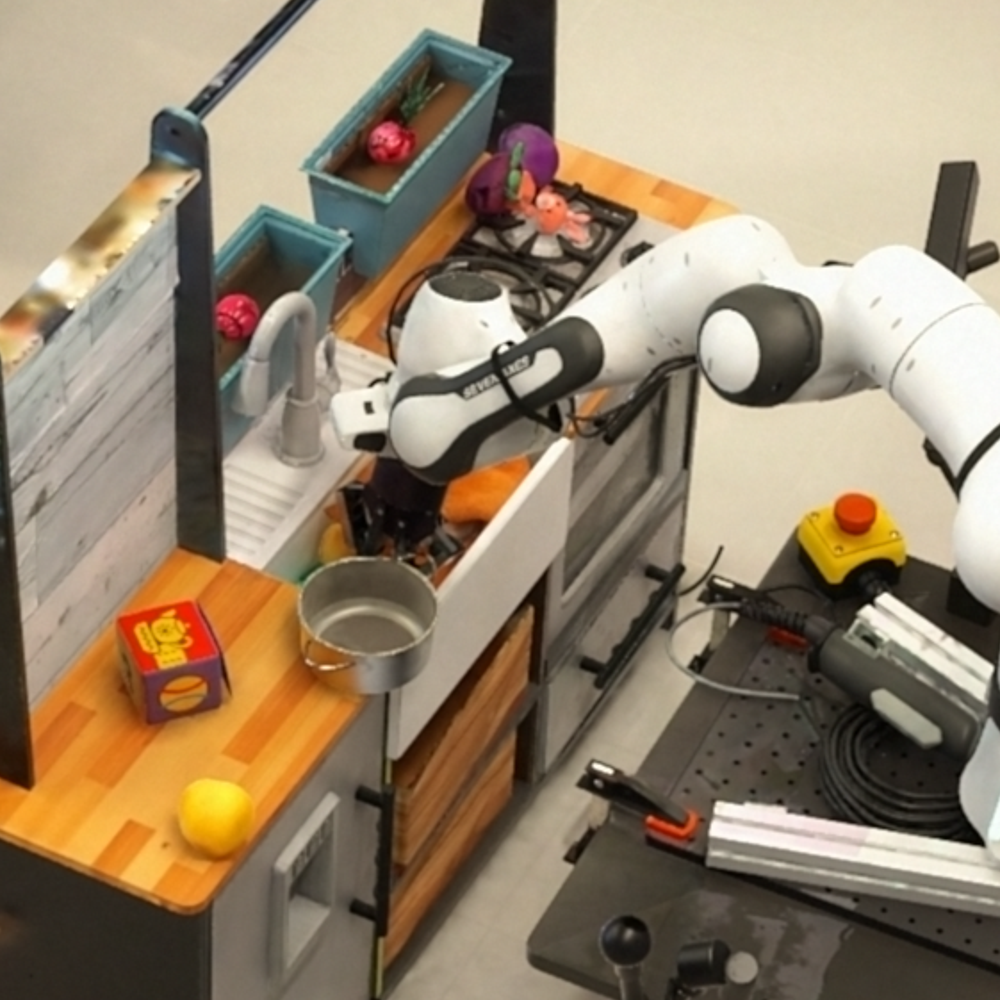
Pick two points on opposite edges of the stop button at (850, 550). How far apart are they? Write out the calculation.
Physical span ≈ 9.0 cm
Edge pixels: (811, 579), (892, 521)
Span in the image = √((892 − 811)² + (579 − 521)²) = 100 px
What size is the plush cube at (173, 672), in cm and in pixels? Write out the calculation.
Physical span ≈ 10.2 cm
Edge pixels: (157, 606), (185, 716)
Span in the image = √((185 − 157)² + (716 − 606)²) = 114 px
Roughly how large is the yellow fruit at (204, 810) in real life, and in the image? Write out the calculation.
Physical span ≈ 6.8 cm
Edge pixels: (180, 799), (249, 833)
Span in the image = √((249 − 180)² + (833 − 799)²) = 77 px
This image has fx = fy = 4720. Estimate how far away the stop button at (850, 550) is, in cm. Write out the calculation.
Distance = focal length × physical span ÷ span in the image = 4720 × 9.0 ÷ 100 = 424.8 cm
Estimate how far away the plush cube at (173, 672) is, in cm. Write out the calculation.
Distance = focal length × physical span ÷ span in the image = 4720 × 10.2 ÷ 114 = 422.3 cm
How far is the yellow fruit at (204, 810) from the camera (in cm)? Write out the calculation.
Distance = focal length × physical span ÷ span in the image = 4720 × 6.8 ÷ 77 = 416.8 cm
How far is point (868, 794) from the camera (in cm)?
405.4
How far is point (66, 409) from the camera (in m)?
4.11
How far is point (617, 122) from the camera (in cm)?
587.5
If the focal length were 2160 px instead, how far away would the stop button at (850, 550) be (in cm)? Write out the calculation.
Distance = focal length × physical span ÷ span in the image = 2160 × 9.0 ÷ 100 = 194.4 cm
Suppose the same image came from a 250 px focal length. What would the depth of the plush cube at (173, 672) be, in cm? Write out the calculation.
Distance = focal length × physical span ÷ span in the image = 250 × 10.2 ÷ 114 = 22.4 cm
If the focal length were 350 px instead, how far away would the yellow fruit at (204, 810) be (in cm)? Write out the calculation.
Distance = focal length × physical span ÷ span in the image = 350 × 6.8 ÷ 77 = 30.9 cm
